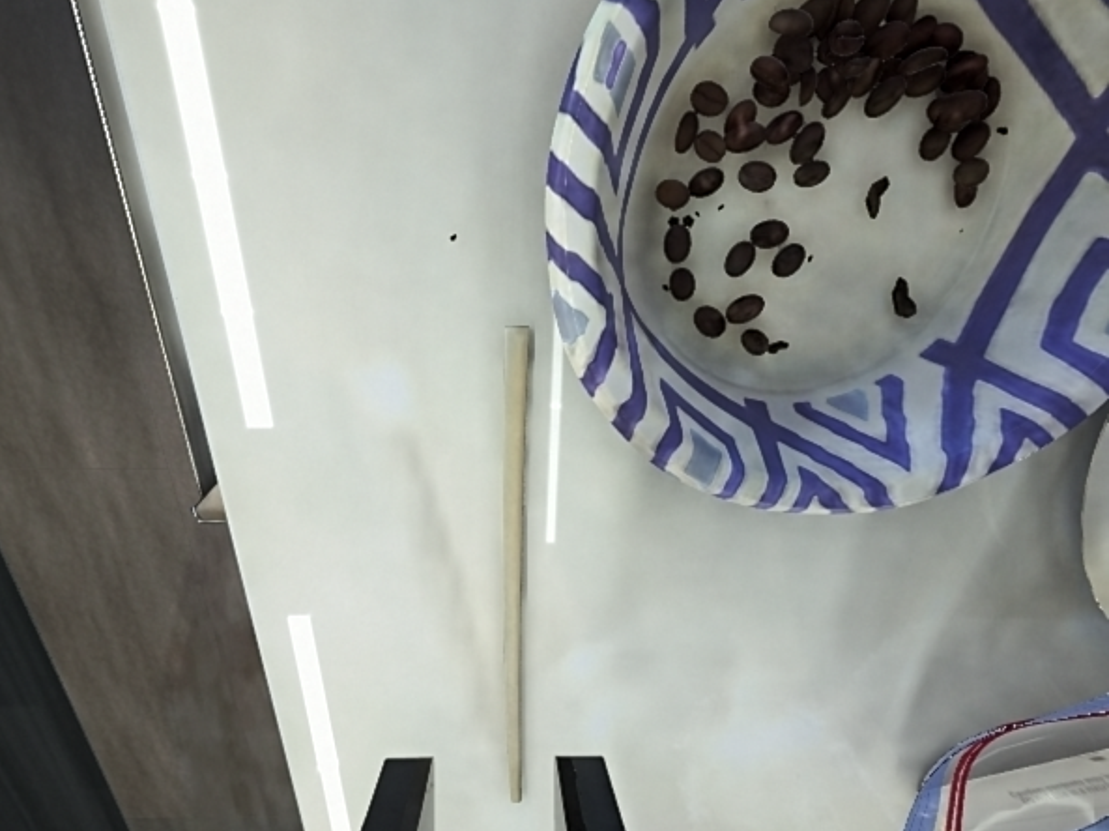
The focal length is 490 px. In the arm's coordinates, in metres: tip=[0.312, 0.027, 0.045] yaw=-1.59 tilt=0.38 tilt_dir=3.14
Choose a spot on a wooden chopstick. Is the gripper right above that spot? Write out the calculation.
Wooden chopstick: pixel (518, 367)
Going straight down, the gripper lands at: (503, 484)
Error right in the image ≈ 0.004 m
Error up in the image ≈ 0.041 m
Image right, in the arm's axes = (cos(yaw), sin(yaw)) = (cos(-1.59), sin(-1.59)) = (-0.019, -1.000)
Image up, in the arm's axes = (-sin(yaw), cos(yaw)) = (1.000, -0.019)
Move = error right × image right + error up × image up = 0.004 × (-0.019, -1.000) + 0.041 × (1.000, -0.019) = (0.041, -0.005) m
Goal = tip + move = (0.312, 0.027) + (0.041, -0.005) = (0.353, 0.022) m
Distance to move = √(0.041² + (-0.005)²) = 0.041 m
Lined up (within 0.02 m)? 0.041 ≥ 0.02, so no
